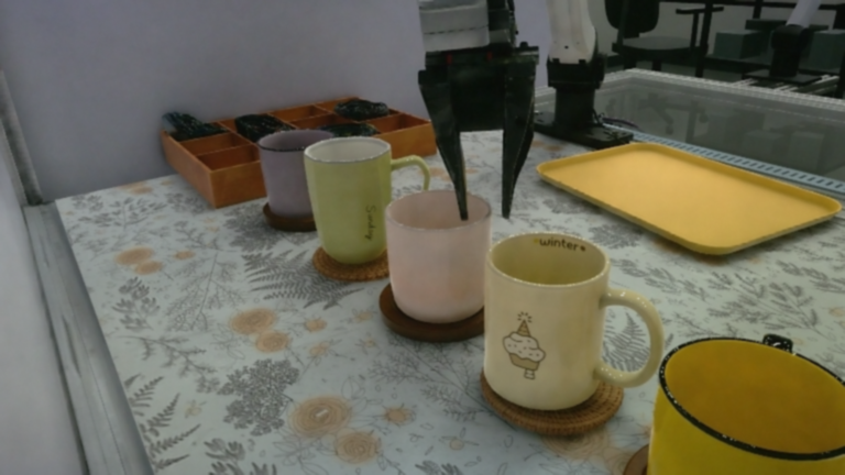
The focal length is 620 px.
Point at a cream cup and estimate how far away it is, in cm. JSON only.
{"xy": [534, 355], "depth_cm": 39.5}
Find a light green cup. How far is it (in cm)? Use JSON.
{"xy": [351, 218], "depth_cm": 58.2}
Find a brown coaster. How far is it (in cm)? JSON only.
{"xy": [291, 224], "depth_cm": 70.9}
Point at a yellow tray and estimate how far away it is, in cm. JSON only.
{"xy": [712, 190], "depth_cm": 76.5}
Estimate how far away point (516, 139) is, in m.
0.456
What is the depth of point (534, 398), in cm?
41.0
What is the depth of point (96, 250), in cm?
69.3
